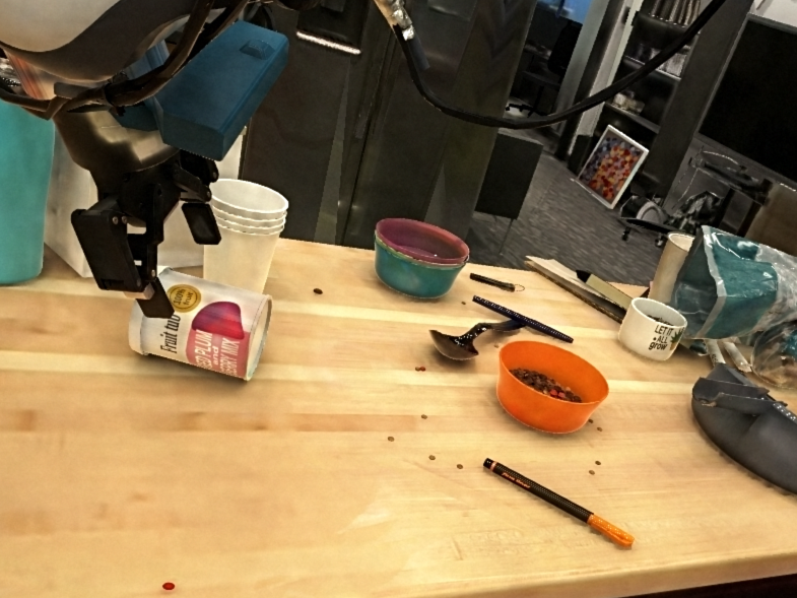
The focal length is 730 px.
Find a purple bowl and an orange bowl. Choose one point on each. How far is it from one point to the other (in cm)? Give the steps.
Purple bowl: at (439, 246), depth: about 97.0 cm
Orange bowl: at (542, 359), depth: about 80.4 cm
Gap across the image: about 20.2 cm
Depth gap = 97.0 - 80.4 = 16.6 cm
Total distance = sqrt(gap across the image^2 + depth gap^2) = sqrt(20.2^2 + 16.6^2) = 26.1 cm
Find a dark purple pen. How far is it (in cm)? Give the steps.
Position in the image: (533, 323)
Edges: (473, 298), (572, 341)
Size in the image = sqrt((572 - 473)^2 + (341 - 298)^2) = 108 px
True size: about 13.9 cm
Distance = focal length * true size / size in the image = 730 * 13.9 / 108 = 94.0 cm
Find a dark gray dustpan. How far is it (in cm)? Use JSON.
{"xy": [749, 413], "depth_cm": 77.7}
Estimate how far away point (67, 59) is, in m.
0.319
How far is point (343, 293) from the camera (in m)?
0.861
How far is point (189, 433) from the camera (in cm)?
56.9
